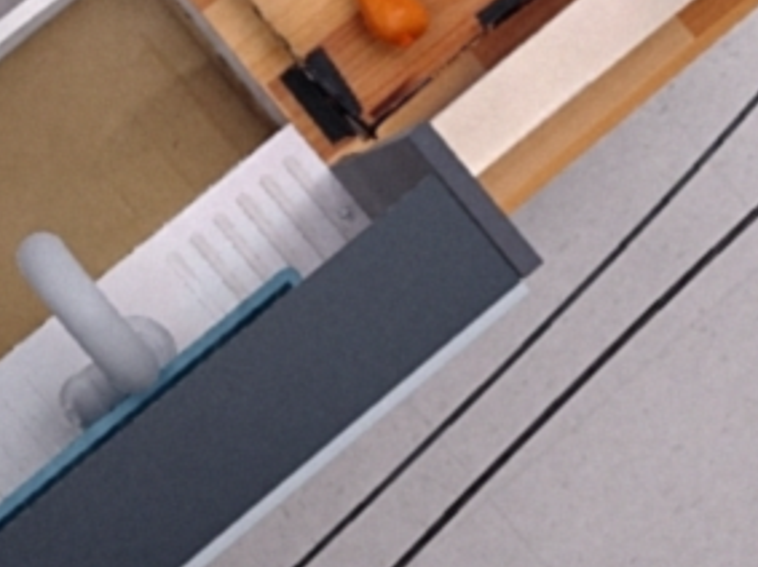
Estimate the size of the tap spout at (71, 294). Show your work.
Actual span ≈ 10.4 cm
Endpoints: (24, 239), (151, 387)
Span in pixels = √((151 - 24)² + (387 - 239)²) = 195 px
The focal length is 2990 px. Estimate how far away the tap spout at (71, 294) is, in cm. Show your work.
Depth = focal length · actual span / span in pixels = 2990 · 10.4 / 195 = 159.5 cm
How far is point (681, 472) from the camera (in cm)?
235.3
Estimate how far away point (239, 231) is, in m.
1.801
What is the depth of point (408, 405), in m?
2.332
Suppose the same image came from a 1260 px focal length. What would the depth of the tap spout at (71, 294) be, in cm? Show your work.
Depth = focal length · actual span / span in pixels = 1260 · 10.4 / 195 = 67.2 cm
